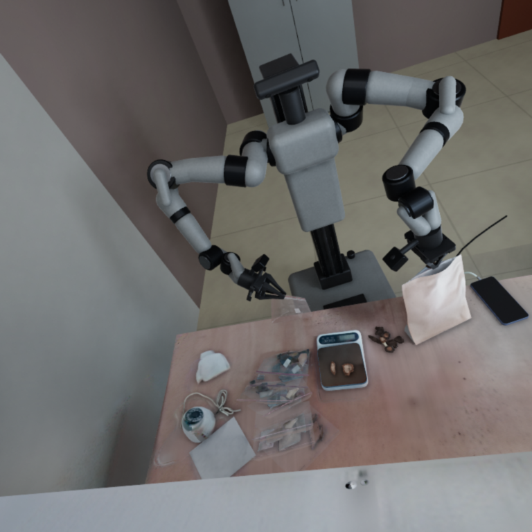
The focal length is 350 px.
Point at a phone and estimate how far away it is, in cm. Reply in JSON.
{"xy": [512, 312], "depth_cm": 97.5}
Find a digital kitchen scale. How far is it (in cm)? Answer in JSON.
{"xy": [351, 345], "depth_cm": 103.5}
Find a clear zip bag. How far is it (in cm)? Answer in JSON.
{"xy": [298, 308], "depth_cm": 109.1}
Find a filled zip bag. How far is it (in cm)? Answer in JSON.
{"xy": [258, 407], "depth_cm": 100.1}
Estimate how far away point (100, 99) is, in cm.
162.3
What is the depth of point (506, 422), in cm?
82.2
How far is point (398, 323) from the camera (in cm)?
106.6
